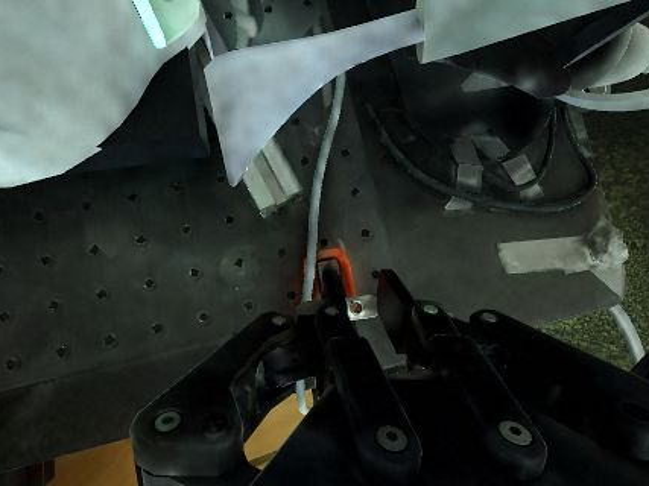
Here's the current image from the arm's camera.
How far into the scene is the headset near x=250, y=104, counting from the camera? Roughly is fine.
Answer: ~8 cm.
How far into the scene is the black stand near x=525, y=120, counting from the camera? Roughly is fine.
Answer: ~25 cm.
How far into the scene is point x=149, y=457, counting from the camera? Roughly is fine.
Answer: ~7 cm.
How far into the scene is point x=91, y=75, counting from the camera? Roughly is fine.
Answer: ~14 cm.
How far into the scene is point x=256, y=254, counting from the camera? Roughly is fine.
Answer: ~21 cm.
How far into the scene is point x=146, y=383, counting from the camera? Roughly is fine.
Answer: ~21 cm.
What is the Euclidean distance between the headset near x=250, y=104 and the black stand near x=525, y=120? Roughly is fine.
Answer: ~23 cm.
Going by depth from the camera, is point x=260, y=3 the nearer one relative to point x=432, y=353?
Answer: No.
